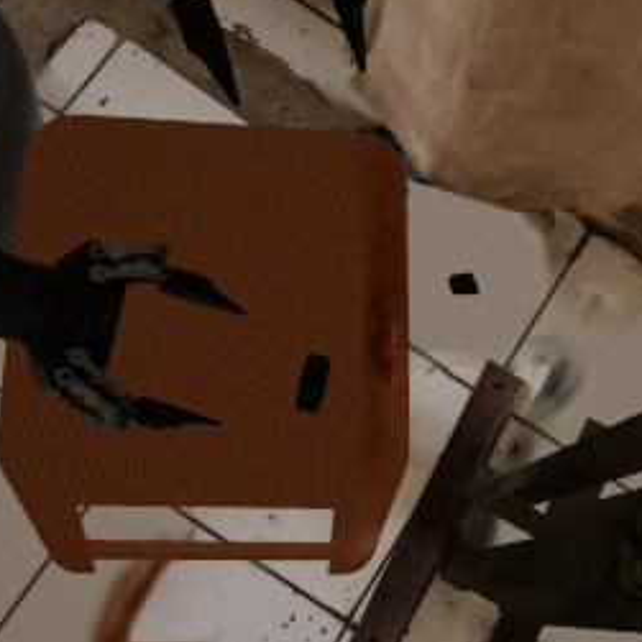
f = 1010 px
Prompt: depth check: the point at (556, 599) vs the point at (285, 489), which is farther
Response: the point at (556, 599)

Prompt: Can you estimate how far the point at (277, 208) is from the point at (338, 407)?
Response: 16 cm

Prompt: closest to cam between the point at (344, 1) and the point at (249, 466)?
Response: the point at (344, 1)

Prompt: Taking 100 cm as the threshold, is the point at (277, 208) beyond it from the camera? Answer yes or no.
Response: no

